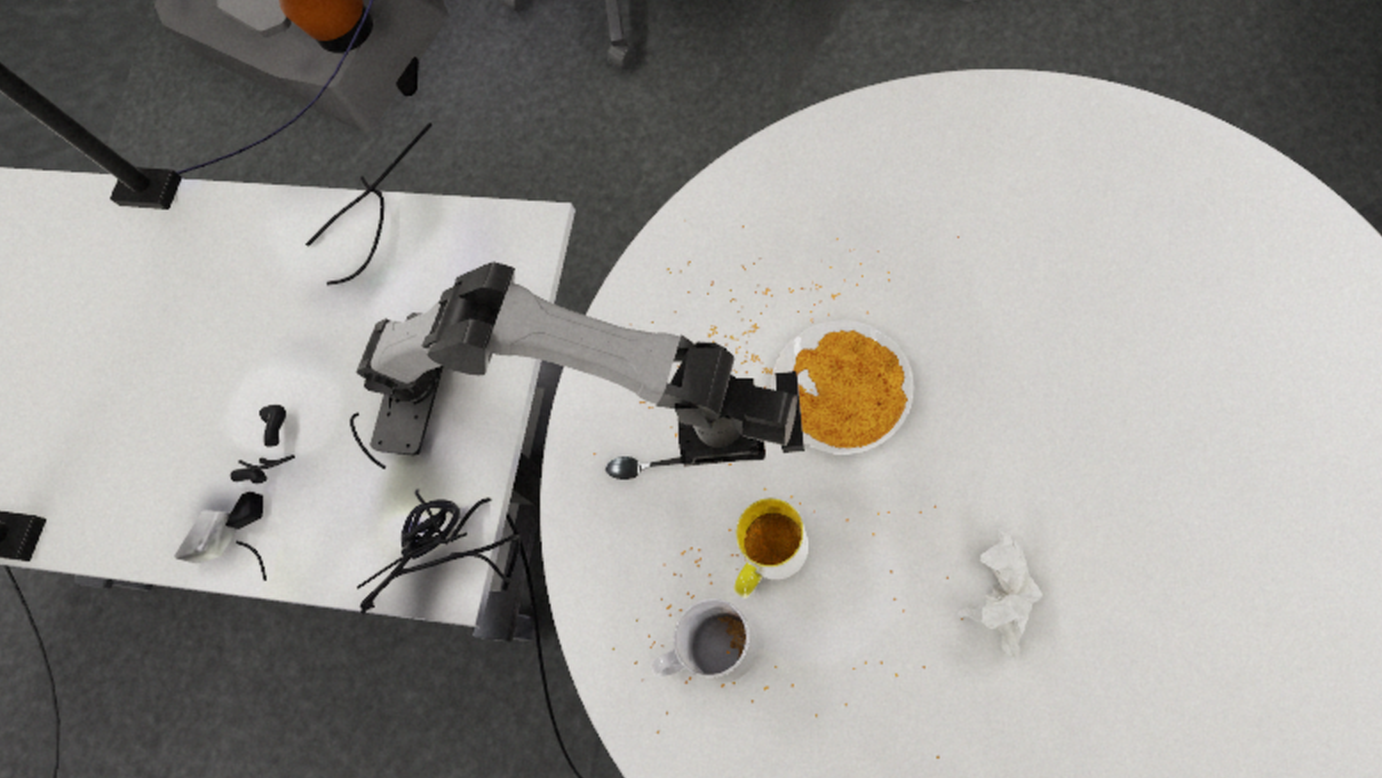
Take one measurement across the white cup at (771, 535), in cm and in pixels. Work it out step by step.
Real size ≈ 10.2 cm
Edges: (770, 579), (773, 497)
Apparent size = √((773 − 770)² + (579 − 497)²) = 82 px
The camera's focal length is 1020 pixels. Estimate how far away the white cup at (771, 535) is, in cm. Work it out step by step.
Depth = focal length × real size ÷ apparent size = 1020 × 10.2 ÷ 82 = 126.9 cm
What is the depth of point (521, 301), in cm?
101.1
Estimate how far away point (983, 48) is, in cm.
238.0
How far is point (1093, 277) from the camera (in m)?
1.379
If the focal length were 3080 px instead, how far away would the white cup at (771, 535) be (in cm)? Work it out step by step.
Depth = focal length × real size ÷ apparent size = 3080 × 10.2 ÷ 82 = 383.1 cm
